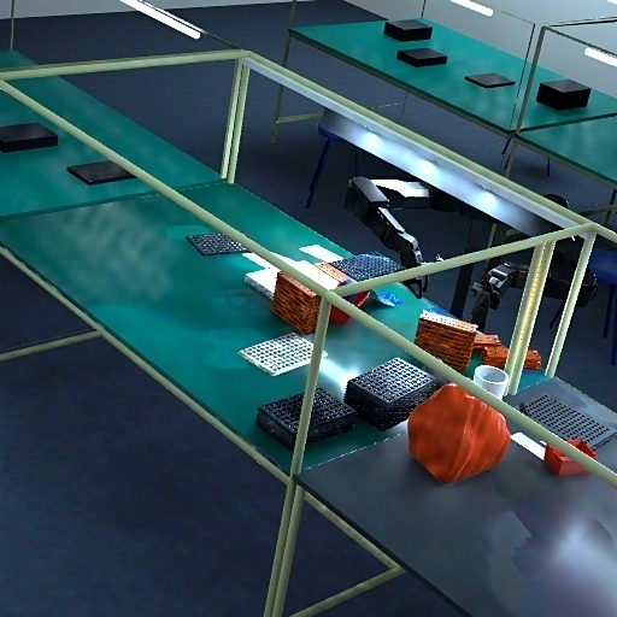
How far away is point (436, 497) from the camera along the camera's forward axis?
3719 millimetres

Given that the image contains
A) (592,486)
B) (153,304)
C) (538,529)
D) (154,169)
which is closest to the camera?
(538,529)

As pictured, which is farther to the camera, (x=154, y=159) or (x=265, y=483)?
(x=154, y=159)

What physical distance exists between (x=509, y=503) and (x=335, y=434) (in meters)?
0.56

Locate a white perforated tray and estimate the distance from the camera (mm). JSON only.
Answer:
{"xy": [278, 354], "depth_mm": 4292}

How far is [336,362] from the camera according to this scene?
14.204 feet

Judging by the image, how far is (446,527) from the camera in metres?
3.60

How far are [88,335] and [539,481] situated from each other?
7.411 ft

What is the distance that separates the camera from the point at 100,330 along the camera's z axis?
4334 millimetres

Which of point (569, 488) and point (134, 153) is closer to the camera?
point (569, 488)

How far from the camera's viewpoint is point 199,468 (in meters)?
4.97

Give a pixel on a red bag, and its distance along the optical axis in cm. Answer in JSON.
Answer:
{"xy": [456, 446], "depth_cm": 369.7}

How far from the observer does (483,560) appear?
3486 millimetres

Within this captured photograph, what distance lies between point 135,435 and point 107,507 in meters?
0.49

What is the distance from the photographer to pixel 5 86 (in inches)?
176.84

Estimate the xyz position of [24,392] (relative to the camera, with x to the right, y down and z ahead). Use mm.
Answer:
(-1145, 338, 5253)

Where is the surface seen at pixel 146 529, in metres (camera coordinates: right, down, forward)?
(-0.571, 0.779, 4.589)

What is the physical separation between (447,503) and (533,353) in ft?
3.20

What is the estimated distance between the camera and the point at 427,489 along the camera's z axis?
374.4cm
